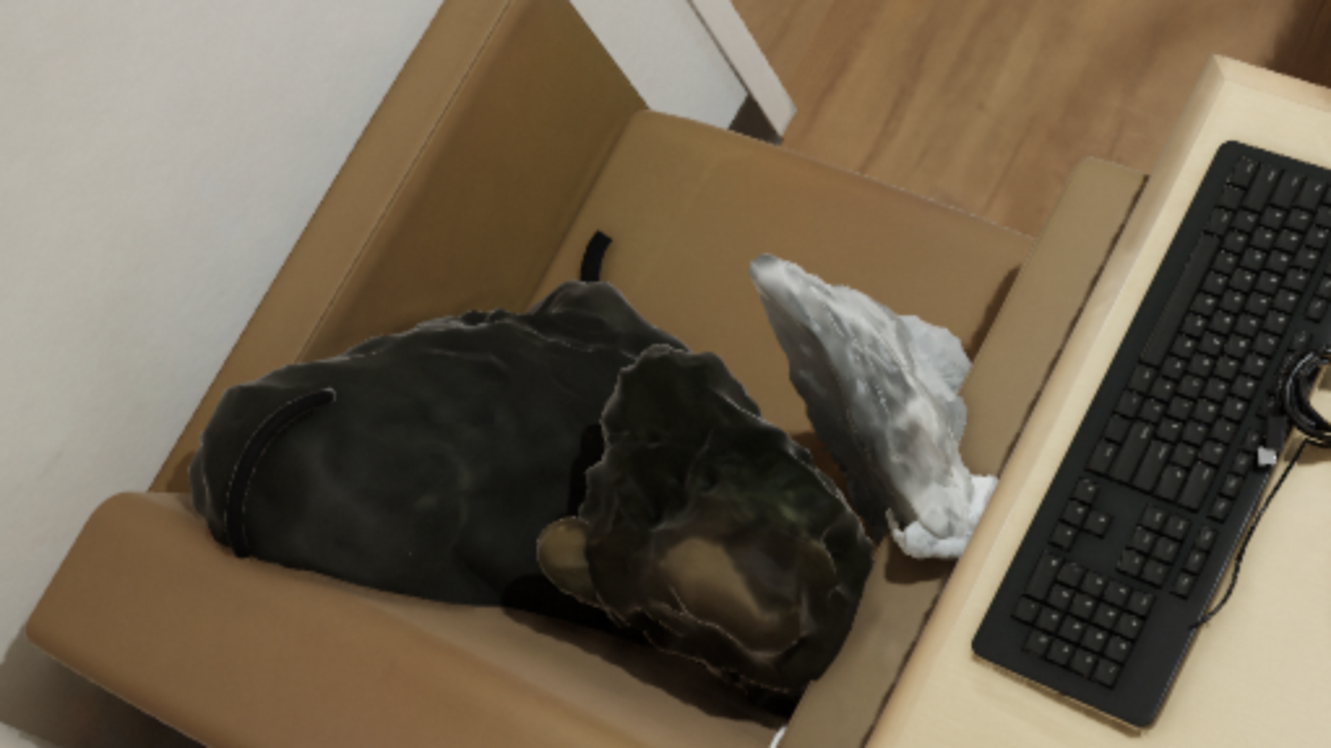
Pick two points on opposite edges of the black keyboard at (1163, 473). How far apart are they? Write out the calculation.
Real size ~ 44.7 cm
Endpoints: (1059, 693), (1310, 164)
Apparent size = sqrt((1310 - 1059)**2 + (693 - 164)**2) = 586 px
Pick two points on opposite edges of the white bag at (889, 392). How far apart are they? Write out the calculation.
Real size ~ 14.1 cm
Endpoints: (815, 430), (965, 355)
Apparent size = sqrt((965 - 815)**2 + (430 - 355)**2) = 168 px
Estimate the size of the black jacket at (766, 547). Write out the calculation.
Real size ~ 23.9 cm
Endpoints: (601, 453), (859, 600)
Apparent size = sqrt((859 - 601)**2 + (600 - 453)**2) = 297 px
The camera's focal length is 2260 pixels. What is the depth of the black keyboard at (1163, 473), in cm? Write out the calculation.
Distance = focal length * real size / apparent size = 2260 * 44.7 / 586 = 172.4 cm
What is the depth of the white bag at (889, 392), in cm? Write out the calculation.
Distance = focal length * real size / apparent size = 2260 * 14.1 / 168 = 189.7 cm
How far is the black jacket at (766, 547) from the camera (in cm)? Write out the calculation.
Distance = focal length * real size / apparent size = 2260 * 23.9 / 297 = 181.9 cm
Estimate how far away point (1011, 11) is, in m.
2.793
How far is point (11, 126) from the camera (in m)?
1.765
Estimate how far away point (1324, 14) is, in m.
2.668
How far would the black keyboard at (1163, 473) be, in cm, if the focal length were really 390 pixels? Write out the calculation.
Distance = focal length * real size / apparent size = 390 * 44.7 / 586 = 29.7 cm
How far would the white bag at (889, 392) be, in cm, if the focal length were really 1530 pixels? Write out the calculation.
Distance = focal length * real size / apparent size = 1530 * 14.1 / 168 = 128.4 cm
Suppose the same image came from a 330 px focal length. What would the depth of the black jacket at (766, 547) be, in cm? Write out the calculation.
Distance = focal length * real size / apparent size = 330 * 23.9 / 297 = 26.6 cm
